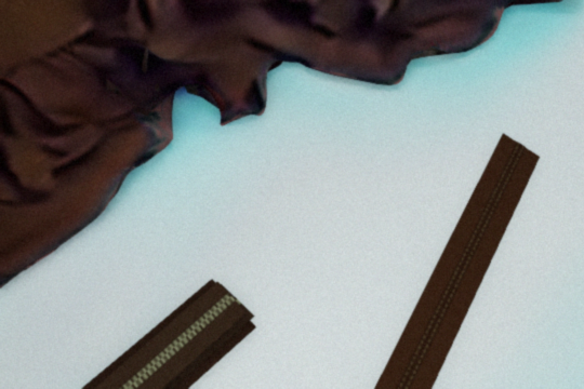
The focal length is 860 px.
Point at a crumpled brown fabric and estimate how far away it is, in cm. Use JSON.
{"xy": [229, 48], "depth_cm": 50.0}
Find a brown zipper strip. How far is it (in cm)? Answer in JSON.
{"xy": [487, 204], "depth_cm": 48.3}
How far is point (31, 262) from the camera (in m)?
0.452
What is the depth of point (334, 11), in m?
0.525
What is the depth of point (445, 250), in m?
0.468
